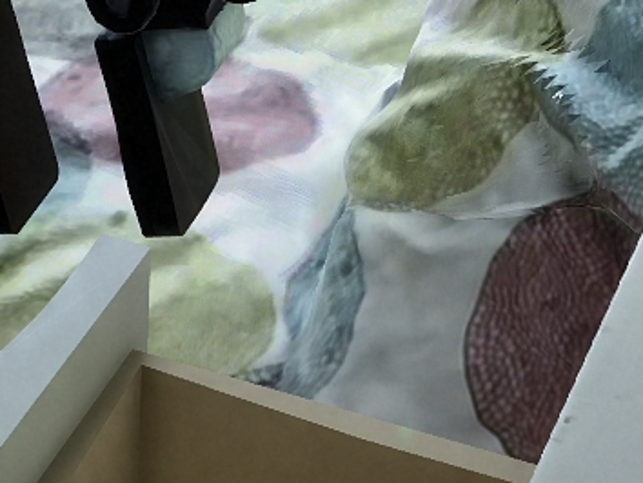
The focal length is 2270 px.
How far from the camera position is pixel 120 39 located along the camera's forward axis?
36.3 centimetres

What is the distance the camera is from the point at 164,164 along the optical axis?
1.224 feet

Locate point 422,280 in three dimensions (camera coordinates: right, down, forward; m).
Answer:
(0.040, 0.015, 0.893)

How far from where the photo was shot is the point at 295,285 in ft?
3.292

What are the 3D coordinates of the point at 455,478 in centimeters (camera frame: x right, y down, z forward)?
(3.8, 6.7, 64.6)

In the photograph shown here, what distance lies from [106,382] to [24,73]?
0.901 ft

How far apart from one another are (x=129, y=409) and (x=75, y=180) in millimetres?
407

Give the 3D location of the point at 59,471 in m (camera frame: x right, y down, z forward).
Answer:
(-0.072, 0.063, 0.631)

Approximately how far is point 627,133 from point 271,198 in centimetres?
26.7

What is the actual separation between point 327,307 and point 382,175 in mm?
61

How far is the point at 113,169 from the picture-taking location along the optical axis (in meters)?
1.068

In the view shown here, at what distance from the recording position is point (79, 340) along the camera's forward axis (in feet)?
2.067

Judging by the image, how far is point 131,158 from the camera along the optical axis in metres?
0.374

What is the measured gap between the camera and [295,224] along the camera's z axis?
41.15 inches

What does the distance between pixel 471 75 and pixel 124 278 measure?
28.6 centimetres

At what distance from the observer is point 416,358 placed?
2.891 ft

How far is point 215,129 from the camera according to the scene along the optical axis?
3.566 feet
